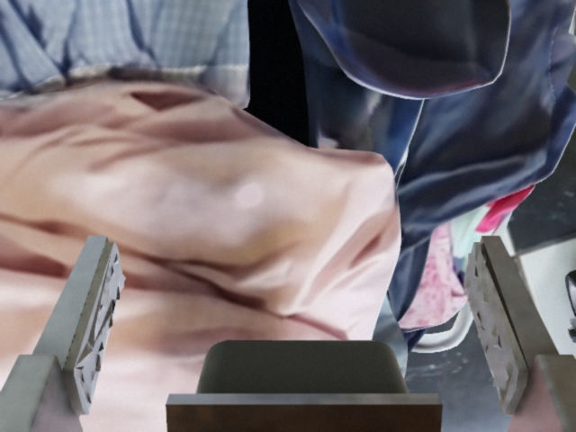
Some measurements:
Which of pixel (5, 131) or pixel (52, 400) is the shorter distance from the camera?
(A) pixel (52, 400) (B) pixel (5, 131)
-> A
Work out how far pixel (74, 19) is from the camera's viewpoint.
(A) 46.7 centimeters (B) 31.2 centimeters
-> B
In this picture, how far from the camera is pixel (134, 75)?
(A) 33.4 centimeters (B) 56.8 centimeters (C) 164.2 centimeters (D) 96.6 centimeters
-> A
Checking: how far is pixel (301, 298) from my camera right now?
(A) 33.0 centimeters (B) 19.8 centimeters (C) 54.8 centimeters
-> A
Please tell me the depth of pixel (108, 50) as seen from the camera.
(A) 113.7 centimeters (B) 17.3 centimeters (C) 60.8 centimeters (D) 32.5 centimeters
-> D
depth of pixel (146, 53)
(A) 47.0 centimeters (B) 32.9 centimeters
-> B
